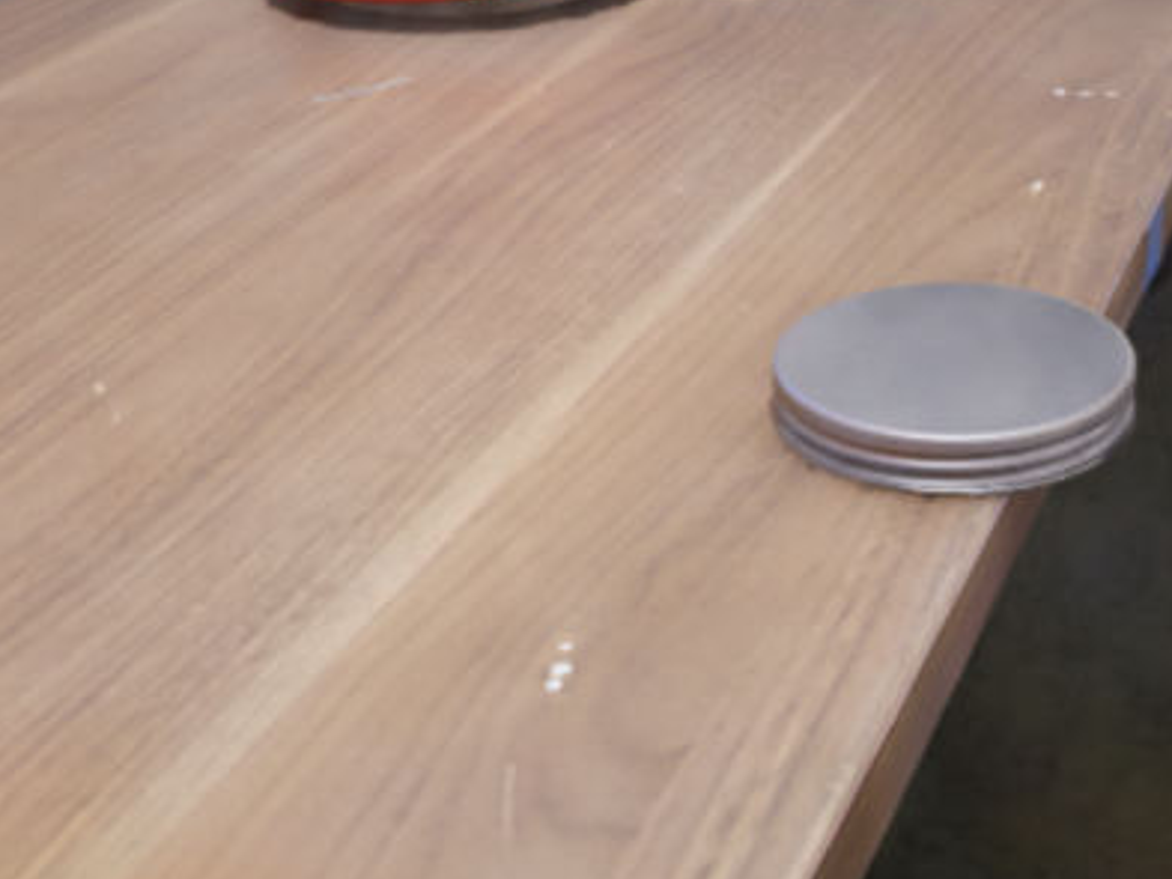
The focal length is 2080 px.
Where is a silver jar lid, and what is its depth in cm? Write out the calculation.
Position in the image: (961, 400)
Edges: (772, 390), (1133, 390)
Size in pixels = 1133 - 772 = 361 px
True size ≈ 8.1 cm
Distance from the camera = focal length * true size / size in pixels = 2080 * 8.1 / 361 = 46.7 cm
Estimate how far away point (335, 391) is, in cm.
50.7
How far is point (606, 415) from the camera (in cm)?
49.2
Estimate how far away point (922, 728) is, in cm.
41.1
